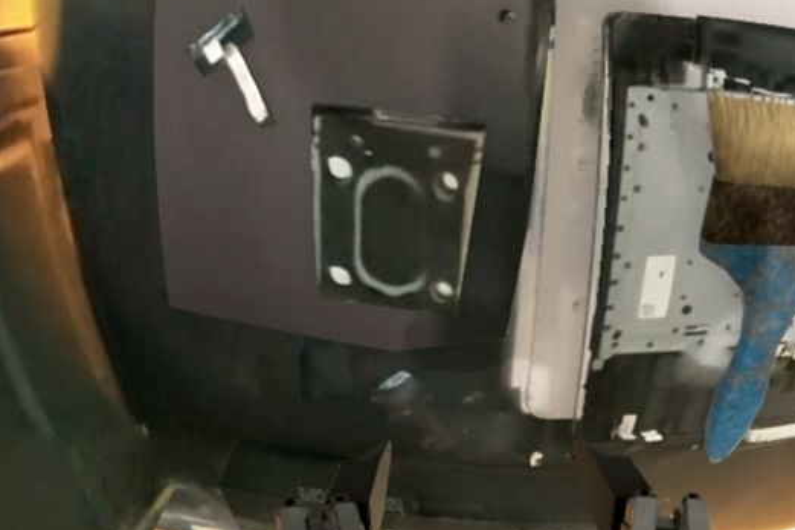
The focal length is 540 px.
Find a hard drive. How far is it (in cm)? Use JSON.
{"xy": [363, 167], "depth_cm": 22.0}
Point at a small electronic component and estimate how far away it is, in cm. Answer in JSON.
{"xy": [240, 29], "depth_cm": 19.7}
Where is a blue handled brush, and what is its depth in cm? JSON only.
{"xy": [775, 222], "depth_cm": 22.2}
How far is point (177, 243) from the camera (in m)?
0.242
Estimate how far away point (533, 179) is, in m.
0.230
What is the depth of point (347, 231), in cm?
23.3
